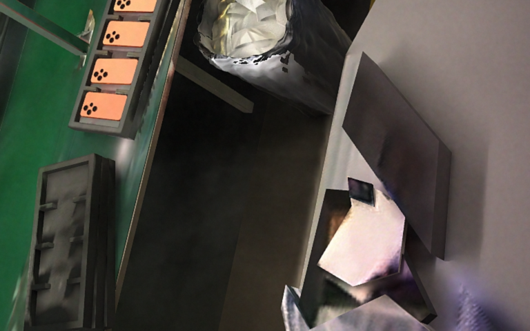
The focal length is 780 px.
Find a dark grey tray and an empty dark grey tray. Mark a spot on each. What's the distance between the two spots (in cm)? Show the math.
Dark grey tray: at (87, 124), depth ≈ 227.0 cm
Empty dark grey tray: at (54, 291), depth ≈ 212.8 cm
Difference across the image ≈ 46.7 cm
Depth difference = 227.0 - 212.8 = 14.2 cm
Distance = √(difference across the image² + depth difference²) = √(46.7² + 14.2²) = 48.8 cm
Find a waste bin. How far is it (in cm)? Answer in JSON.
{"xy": [317, 44], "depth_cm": 240.8}
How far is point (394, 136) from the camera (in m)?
1.77
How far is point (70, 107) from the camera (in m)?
2.43
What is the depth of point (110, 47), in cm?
233.9
